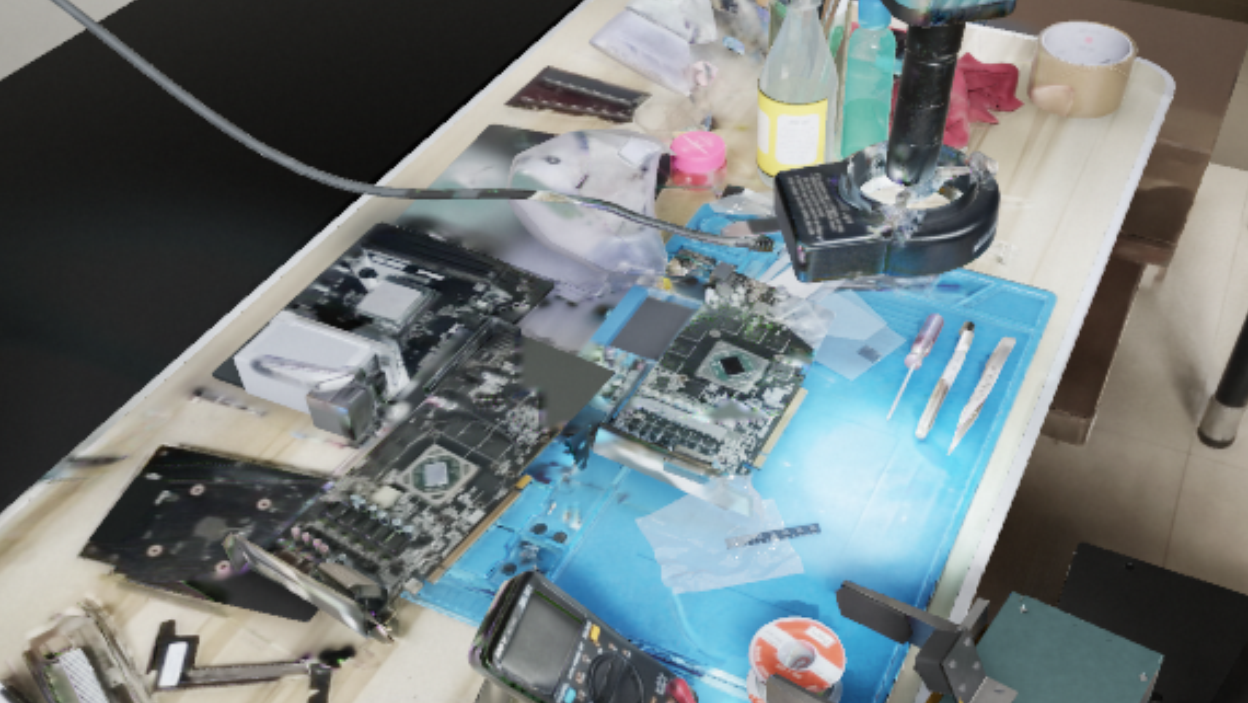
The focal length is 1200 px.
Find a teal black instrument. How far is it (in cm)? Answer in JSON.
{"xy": [837, 233], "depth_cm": 62.0}
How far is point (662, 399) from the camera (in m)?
0.838
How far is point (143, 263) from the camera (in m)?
1.018
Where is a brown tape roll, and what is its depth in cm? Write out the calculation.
Position in the image: (1062, 86)
Edges: (1033, 57), (1129, 81)
Size in the image = √((1129 − 1033)² + (81 − 57)²) = 99 px
True size ≈ 8.8 cm
Distance from the camera = focal length × true size / size in the image = 1200 × 8.8 / 99 = 106.7 cm
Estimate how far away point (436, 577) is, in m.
0.730
